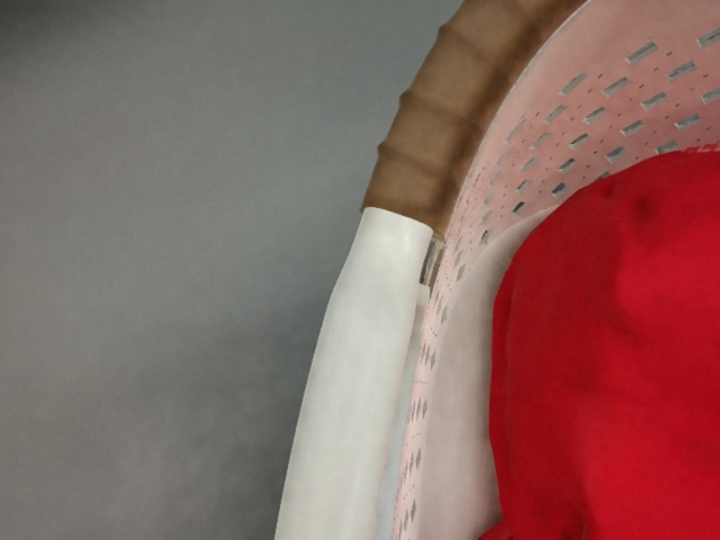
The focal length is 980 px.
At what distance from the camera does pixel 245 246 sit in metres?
0.280

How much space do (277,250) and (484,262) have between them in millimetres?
62

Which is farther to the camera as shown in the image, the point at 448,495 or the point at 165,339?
the point at 165,339

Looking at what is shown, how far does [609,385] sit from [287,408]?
0.111 meters

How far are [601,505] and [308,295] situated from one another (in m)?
0.112

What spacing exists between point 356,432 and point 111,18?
0.737 ft

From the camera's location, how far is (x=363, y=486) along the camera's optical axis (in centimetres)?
9.2

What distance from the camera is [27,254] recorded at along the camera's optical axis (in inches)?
11.00

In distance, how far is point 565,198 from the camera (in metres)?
0.249

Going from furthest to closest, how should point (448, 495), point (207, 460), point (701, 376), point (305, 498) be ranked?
1. point (207, 460)
2. point (448, 495)
3. point (701, 376)
4. point (305, 498)

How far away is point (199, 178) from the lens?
0.927 feet

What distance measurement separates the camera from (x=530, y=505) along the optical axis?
21.8cm

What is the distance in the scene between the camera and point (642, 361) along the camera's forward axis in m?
0.186

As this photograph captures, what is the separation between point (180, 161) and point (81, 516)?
10.3 cm

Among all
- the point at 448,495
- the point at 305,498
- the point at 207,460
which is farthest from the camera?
the point at 207,460

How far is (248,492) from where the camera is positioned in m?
0.273

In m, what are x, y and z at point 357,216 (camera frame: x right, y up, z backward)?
(-0.001, 0.015, -0.282)

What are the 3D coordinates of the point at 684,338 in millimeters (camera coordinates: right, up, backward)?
(59, -12, -177)

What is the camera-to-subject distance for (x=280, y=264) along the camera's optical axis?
280 mm

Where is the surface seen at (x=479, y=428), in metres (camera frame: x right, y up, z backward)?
(0.031, -0.041, -0.255)

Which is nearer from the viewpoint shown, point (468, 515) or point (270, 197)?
point (468, 515)

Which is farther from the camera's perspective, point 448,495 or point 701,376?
point 448,495

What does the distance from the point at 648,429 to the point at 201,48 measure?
0.554 feet
